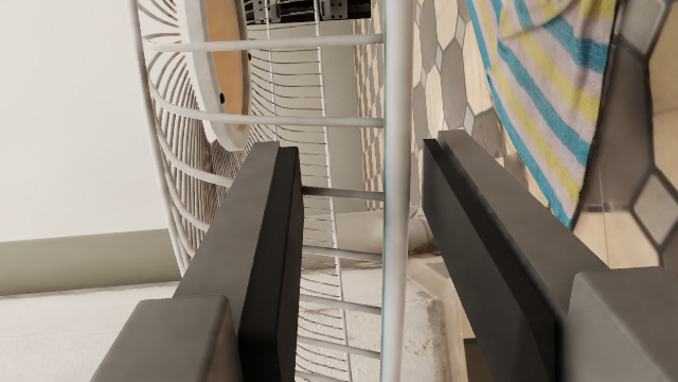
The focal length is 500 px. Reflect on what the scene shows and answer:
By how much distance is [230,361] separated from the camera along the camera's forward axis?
36 mm

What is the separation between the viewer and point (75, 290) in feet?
3.29

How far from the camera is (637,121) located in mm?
401

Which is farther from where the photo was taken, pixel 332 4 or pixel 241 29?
pixel 332 4

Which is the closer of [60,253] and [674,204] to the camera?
[674,204]

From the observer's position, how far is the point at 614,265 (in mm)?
448

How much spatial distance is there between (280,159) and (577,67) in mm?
471

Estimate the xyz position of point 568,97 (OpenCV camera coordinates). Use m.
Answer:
(0.225, -0.092, 0.489)

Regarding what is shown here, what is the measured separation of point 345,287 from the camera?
78.0 centimetres

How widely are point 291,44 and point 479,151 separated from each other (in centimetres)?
3.0

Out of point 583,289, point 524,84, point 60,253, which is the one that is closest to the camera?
point 583,289

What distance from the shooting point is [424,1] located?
3.543 feet

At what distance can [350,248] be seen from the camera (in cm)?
95.2

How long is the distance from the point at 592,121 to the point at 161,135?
1.456 ft

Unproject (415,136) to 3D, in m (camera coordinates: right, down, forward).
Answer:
(0.198, -0.141, 1.284)

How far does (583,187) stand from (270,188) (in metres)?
0.49

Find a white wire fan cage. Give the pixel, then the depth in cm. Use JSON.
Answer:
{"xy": [227, 81], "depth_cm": 27.5}

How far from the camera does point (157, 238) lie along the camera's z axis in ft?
3.12
